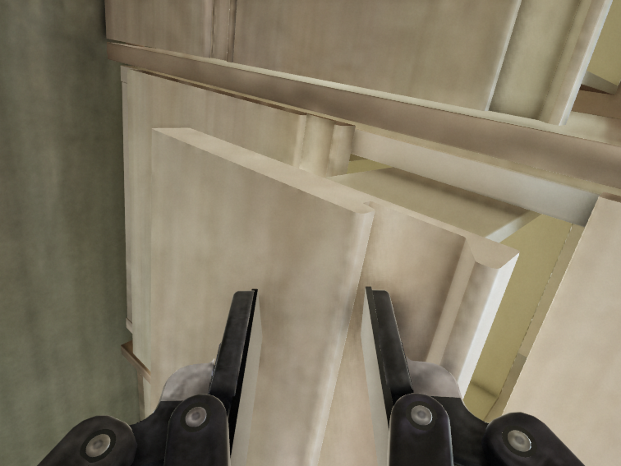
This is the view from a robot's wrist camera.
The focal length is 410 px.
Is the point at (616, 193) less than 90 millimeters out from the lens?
nope
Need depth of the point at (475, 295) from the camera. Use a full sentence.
The camera is separated from the point at (475, 295) by 97 millimeters.
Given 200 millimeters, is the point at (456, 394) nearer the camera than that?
yep
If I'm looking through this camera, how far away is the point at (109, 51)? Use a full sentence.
The point at (109, 51) appears at a camera distance of 483 millimeters.
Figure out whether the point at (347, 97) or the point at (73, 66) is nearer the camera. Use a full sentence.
Weighing the point at (73, 66) against the point at (347, 97) for camera distance, the nearer is the point at (347, 97).
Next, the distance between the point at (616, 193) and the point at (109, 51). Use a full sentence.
Going straight from the point at (616, 193) to the point at (109, 51) covers 516 millimeters.
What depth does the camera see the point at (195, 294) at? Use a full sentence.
The camera sees the point at (195, 294) at a depth of 181 millimeters.
